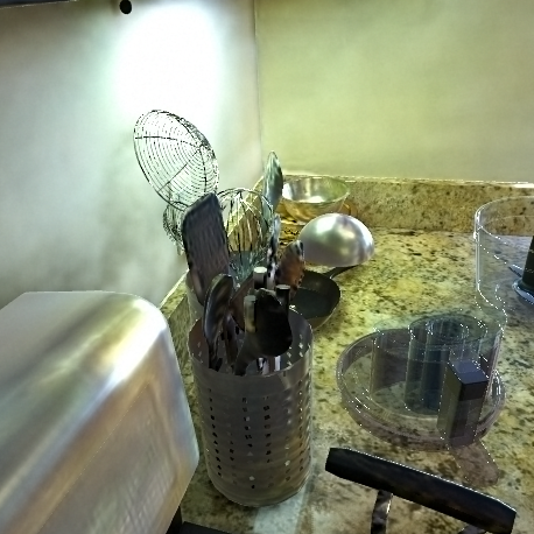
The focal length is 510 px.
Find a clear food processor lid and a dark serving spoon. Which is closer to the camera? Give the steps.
Clear food processor lid: at (408, 419), depth: about 57.5 cm
Dark serving spoon: at (219, 290), depth: about 43.9 cm
Depths: 43.9 < 57.5
Closer: dark serving spoon
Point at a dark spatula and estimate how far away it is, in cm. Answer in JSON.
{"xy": [201, 247], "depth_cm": 47.3}
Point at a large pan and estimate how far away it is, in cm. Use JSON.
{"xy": [398, 482], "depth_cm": 39.6}
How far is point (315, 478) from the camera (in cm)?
56.0
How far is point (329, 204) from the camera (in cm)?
90.4
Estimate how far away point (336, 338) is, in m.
0.770
